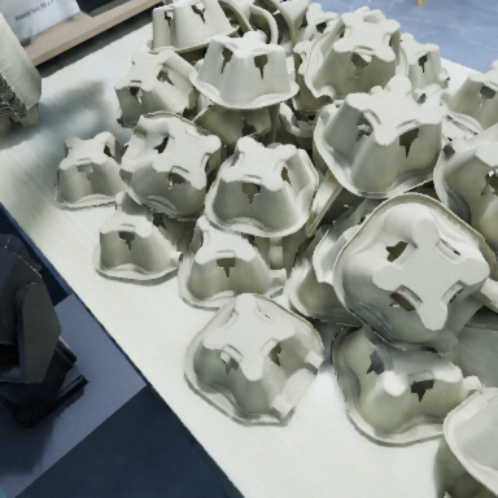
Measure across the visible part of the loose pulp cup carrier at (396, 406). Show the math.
Physical size ≈ 7.6 cm
Edges: (388, 442), (410, 351)
Size in the image = √((410 − 388)² + (442 − 351)²) = 94 px
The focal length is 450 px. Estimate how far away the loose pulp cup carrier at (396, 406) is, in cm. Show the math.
Depth = focal length × physical size ÷ size in the image = 450 × 7.6 ÷ 94 = 36.4 cm
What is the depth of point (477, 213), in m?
0.352
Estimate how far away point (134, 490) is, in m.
0.544
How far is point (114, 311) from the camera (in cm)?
46.2
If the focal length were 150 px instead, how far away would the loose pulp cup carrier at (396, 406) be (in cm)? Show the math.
Depth = focal length × physical size ÷ size in the image = 150 × 7.6 ÷ 94 = 12.1 cm
